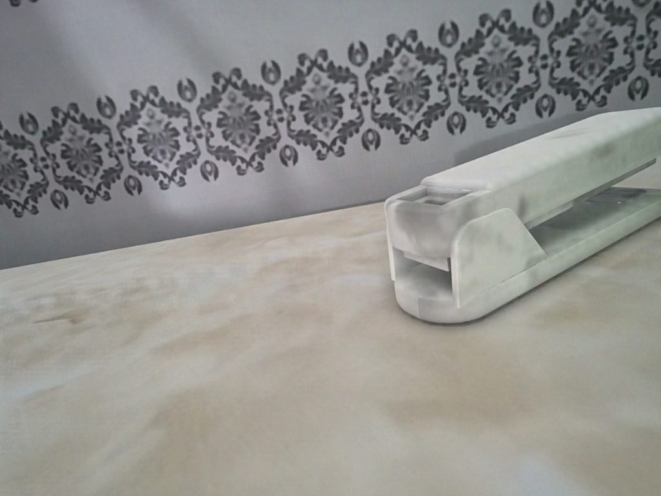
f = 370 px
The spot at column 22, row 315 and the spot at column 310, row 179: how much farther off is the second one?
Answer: Roughly 9.6 centimeters farther from the camera.
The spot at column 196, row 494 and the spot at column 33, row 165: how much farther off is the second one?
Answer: Roughly 20.8 centimeters farther from the camera.
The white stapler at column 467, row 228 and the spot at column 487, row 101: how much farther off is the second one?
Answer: Roughly 16.0 centimeters farther from the camera.
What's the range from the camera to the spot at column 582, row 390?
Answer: 7.2 centimeters from the camera.
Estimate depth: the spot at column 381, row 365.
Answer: Looks like 9.0 centimeters.
